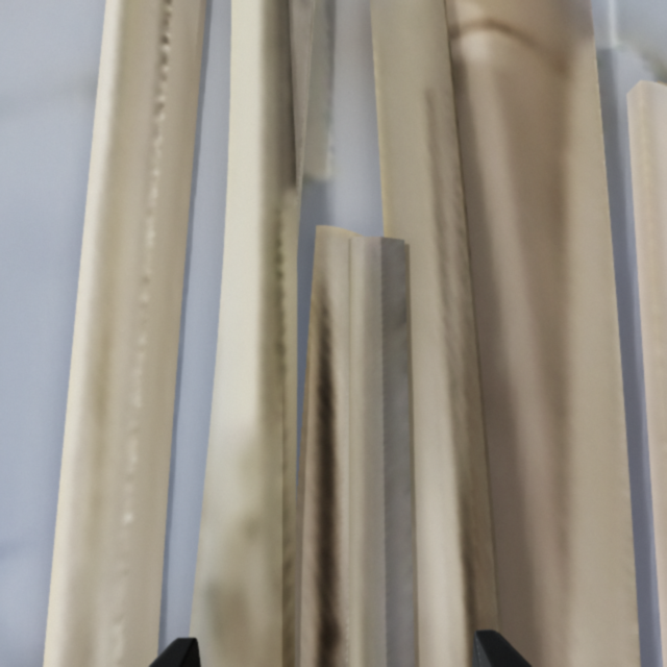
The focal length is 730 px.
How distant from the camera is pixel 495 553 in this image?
0.12 metres

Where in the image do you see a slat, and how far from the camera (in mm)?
[327, 400], 131 mm

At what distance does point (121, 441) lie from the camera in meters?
0.13

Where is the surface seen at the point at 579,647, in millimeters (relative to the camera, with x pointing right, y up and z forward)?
(42, -53, 124)

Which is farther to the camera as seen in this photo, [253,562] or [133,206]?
[133,206]

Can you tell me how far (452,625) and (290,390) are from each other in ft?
0.16

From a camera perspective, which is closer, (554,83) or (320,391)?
(320,391)

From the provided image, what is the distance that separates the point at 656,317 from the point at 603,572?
0.05 m

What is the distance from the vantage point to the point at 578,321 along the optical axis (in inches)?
5.47

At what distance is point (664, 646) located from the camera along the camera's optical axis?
0.12 meters

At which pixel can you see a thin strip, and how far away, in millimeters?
(369,410), 125 millimeters

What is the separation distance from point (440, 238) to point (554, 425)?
0.133ft

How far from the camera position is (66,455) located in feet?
0.42

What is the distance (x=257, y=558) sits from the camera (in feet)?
0.39

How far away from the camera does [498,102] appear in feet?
0.50

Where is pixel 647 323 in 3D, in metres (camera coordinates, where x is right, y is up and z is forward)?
(0.059, 0.002, 0.137)

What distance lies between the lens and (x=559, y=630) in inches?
4.90
